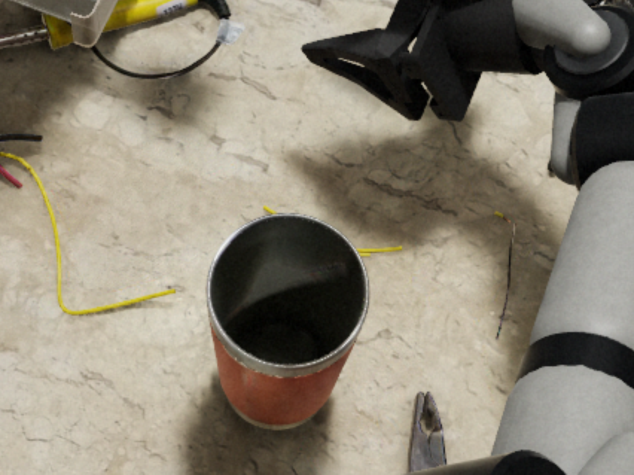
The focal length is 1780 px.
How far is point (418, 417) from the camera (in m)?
1.065
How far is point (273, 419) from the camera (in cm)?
103.7
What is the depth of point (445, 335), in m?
1.108
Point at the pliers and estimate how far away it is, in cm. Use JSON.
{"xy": [426, 450], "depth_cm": 105.7}
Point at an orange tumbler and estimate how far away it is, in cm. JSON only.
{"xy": [268, 323], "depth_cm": 108.7}
